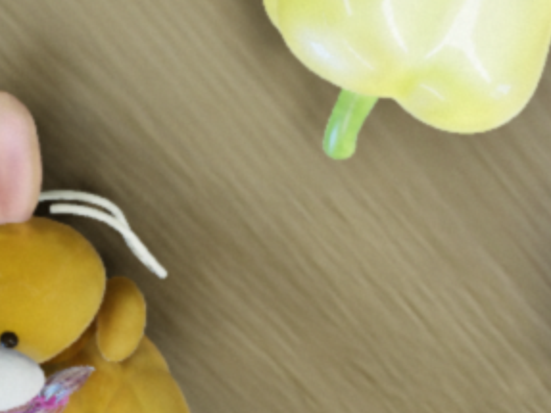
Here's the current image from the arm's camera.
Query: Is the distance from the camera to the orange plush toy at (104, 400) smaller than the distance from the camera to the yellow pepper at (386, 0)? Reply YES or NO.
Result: NO.
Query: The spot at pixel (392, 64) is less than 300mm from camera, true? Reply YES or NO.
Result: YES.
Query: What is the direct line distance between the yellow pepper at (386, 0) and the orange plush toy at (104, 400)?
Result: 99mm.
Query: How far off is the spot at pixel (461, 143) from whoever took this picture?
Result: 213mm.
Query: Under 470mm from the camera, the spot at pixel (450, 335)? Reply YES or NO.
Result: YES.
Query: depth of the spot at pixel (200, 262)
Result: 223mm.
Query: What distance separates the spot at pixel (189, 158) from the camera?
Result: 211mm.
